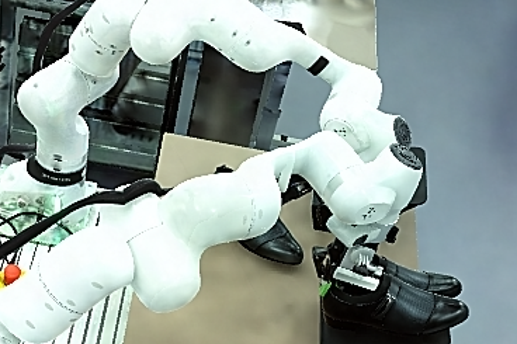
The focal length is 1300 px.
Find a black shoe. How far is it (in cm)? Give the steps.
Location: (403, 312)
Edges: (321, 296), (468, 313)
Size in the image = sqrt((468 - 321)^2 + (313 - 296)^2) = 148 px
Real size: about 28.1 cm
Distance from the camera = focal length * real size / size in the image = 1300 * 28.1 / 148 = 246.8 cm
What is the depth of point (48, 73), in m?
2.66
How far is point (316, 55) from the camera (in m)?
2.55
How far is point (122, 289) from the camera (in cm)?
280.9
